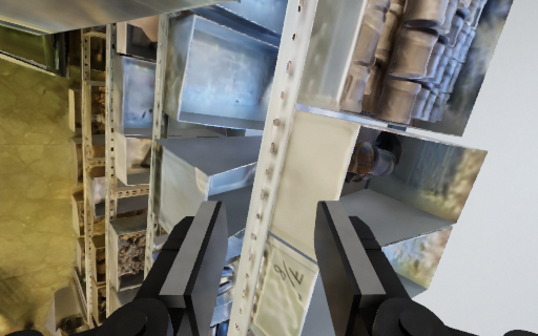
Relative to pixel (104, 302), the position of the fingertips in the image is higher.
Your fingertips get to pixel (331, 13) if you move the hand 0.052 metres to the right, 0.081 metres up and 0.183 metres forward.
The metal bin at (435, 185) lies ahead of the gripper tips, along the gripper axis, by 0.300 metres.
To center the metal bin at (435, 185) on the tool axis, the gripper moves 0.283 metres to the right and 0.157 metres down.
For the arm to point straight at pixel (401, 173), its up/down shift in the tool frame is 0.155 metres down.
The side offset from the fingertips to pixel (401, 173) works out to 0.243 metres to the right.
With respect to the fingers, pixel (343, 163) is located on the right.
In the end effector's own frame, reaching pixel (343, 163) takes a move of 0.059 metres to the right, 0.028 metres down and 0.115 metres forward.
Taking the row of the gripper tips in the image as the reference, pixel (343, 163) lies above it.
